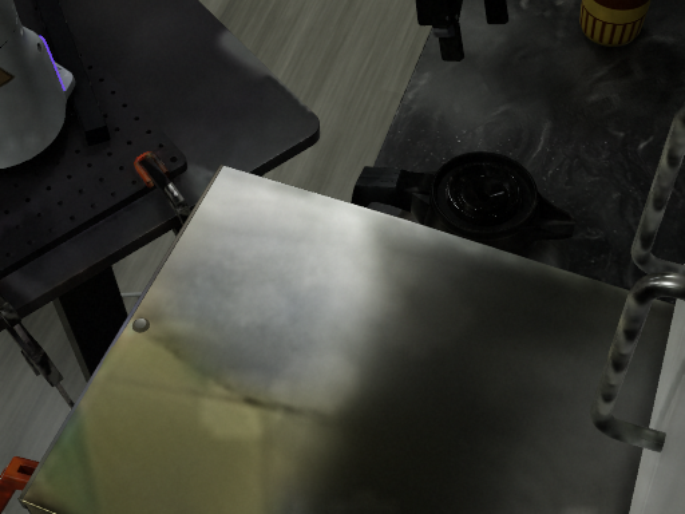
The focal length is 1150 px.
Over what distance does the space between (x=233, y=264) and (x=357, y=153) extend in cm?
171.0

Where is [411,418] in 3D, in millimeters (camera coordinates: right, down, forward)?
(33, 77, 552)

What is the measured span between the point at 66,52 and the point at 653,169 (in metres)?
0.67

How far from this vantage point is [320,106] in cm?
237.4

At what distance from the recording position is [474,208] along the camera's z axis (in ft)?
3.17

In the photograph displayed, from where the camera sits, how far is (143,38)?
138.3 cm

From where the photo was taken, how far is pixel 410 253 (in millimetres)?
606

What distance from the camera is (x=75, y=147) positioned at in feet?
4.17

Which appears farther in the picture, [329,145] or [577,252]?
[329,145]

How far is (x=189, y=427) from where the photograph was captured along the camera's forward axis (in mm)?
552

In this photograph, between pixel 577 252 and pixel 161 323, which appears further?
pixel 577 252

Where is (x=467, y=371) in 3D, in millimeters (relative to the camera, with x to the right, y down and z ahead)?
(61, 56, 566)

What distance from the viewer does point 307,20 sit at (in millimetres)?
2519

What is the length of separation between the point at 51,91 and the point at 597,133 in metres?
0.58

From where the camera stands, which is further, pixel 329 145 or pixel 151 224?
pixel 329 145

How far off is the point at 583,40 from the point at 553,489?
0.88 metres

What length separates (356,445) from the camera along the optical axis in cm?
54.5
